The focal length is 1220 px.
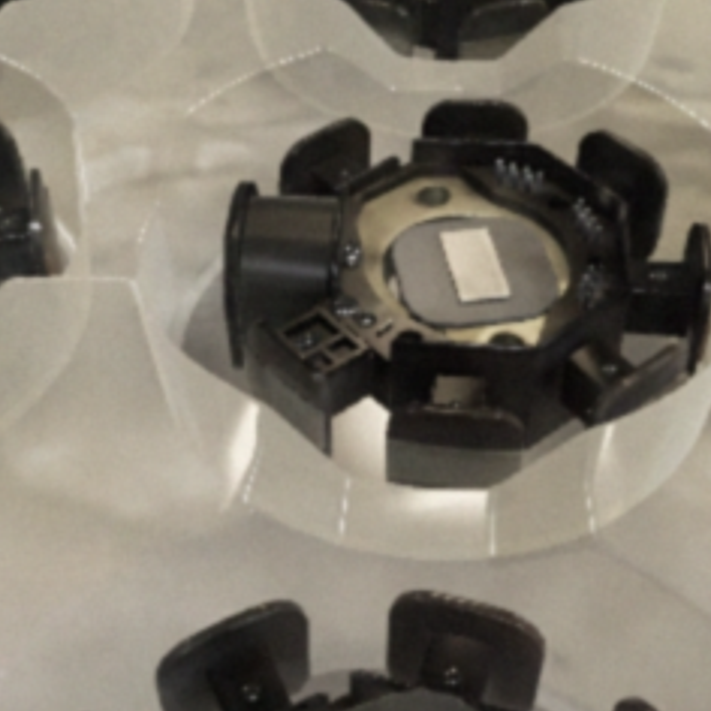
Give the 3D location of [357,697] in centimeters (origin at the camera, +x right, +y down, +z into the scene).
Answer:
(0.0, 4.3, 15.3)

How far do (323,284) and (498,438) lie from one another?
0.136 ft

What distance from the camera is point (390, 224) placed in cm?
22.2

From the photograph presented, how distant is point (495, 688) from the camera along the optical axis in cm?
16.8

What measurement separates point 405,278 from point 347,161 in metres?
0.036

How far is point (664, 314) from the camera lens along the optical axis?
0.692 ft

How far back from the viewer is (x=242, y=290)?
0.204 meters

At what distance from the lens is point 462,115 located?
23.8 centimetres

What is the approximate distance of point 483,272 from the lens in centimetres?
20.8

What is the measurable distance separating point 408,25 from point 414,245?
7.1cm

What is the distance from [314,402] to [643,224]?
79 mm

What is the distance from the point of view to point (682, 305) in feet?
0.685

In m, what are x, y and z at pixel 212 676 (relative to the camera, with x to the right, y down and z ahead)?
(-0.019, 0.041, 0.158)

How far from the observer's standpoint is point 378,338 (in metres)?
0.198

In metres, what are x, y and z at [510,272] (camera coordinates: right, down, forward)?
(0.027, -0.014, 0.210)

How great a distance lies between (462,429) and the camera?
0.182 m

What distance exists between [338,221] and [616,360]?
0.051 metres
